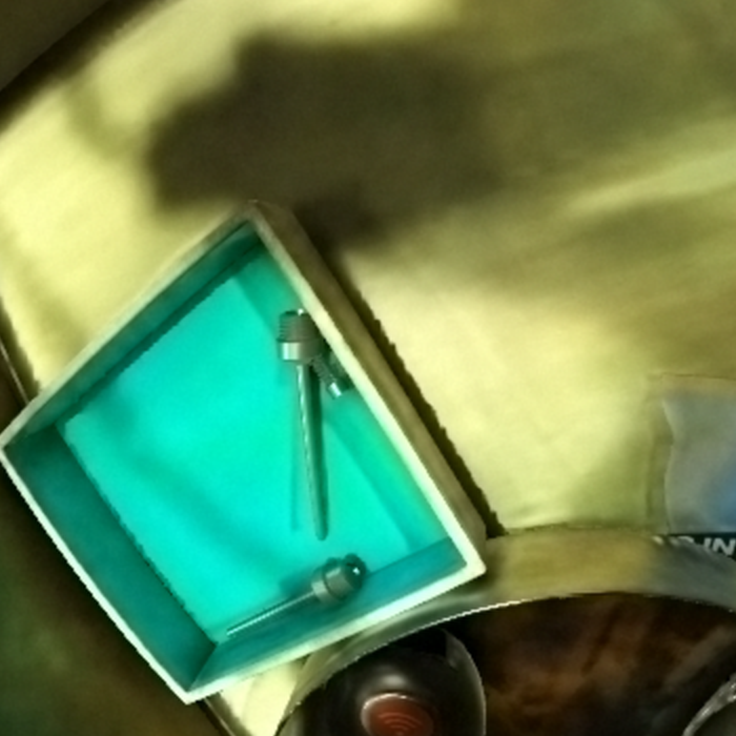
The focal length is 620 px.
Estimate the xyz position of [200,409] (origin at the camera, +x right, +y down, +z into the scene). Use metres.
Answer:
(-0.032, 0.007, 0.115)

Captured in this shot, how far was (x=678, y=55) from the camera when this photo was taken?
8.6cm

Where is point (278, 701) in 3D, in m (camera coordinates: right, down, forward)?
(-0.023, 0.078, 0.131)

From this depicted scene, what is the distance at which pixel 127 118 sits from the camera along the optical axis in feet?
0.356

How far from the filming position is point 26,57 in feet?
0.351

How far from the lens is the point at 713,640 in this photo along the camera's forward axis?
104 millimetres

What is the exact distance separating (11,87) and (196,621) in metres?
0.126

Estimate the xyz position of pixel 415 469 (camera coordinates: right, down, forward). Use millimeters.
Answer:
(7, 15, 93)

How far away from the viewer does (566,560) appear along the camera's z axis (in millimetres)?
93

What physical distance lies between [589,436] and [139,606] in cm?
9.6

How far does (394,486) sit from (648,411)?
0.048 m

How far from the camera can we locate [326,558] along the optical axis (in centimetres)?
11.7

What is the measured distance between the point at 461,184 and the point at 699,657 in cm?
10.4

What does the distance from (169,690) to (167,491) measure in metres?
0.050

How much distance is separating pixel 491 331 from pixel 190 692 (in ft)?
0.304

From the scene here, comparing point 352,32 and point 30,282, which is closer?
point 352,32

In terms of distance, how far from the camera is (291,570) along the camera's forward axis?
0.119 m

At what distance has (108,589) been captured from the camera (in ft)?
0.368

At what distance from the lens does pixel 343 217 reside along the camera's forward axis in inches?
4.11
